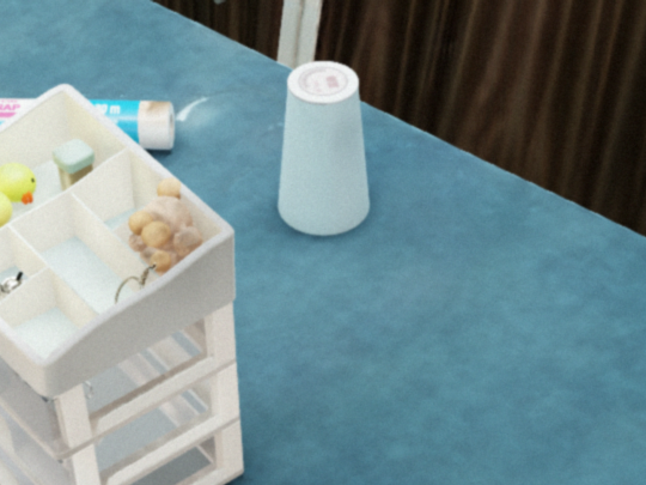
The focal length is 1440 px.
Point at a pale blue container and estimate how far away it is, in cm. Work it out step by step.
Location: (334, 147)
Edge pixels: (321, 235), (334, 62)
Size in the image = √((334 − 321)² + (235 − 62)²) = 173 px
True size ≈ 15.4 cm
Distance from the camera = focal length × true size ÷ size in the image = 1440 × 15.4 ÷ 173 = 128.2 cm
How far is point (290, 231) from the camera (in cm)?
129.8
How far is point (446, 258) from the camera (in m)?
1.273
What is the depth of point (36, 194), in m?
1.041
